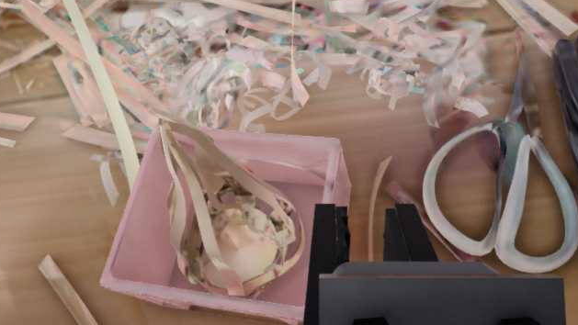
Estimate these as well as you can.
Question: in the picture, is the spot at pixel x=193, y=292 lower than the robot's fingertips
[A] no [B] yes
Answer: [B] yes

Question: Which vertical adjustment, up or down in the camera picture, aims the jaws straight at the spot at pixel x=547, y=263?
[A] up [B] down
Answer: [B] down

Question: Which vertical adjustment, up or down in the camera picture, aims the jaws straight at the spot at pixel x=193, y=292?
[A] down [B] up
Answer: [A] down

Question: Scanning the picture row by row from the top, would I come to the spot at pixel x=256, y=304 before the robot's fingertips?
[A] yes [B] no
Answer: [B] no

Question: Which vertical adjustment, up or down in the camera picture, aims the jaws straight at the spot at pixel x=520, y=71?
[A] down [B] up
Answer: [B] up

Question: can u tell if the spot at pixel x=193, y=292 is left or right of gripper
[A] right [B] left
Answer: [B] left

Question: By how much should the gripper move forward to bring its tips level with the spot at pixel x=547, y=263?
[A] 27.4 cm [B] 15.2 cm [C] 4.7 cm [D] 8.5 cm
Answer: [D] 8.5 cm

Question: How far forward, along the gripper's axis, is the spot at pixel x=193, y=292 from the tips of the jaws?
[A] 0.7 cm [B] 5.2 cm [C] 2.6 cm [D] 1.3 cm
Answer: [B] 5.2 cm

